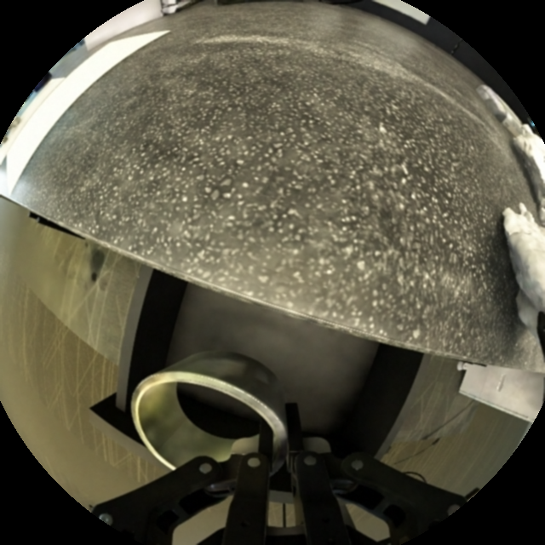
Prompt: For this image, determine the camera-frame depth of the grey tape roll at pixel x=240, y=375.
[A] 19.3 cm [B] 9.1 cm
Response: [B] 9.1 cm

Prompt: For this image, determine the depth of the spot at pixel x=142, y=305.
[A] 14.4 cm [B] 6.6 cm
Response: [A] 14.4 cm

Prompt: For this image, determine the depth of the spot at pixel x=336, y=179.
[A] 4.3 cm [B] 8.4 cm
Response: [B] 8.4 cm

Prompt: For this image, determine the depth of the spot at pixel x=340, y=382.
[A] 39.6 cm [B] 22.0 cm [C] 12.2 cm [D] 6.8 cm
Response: [B] 22.0 cm

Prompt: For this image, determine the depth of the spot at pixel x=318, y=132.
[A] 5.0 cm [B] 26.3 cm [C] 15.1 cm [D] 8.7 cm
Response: [D] 8.7 cm

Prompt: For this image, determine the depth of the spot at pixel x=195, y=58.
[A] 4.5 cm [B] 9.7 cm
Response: [B] 9.7 cm

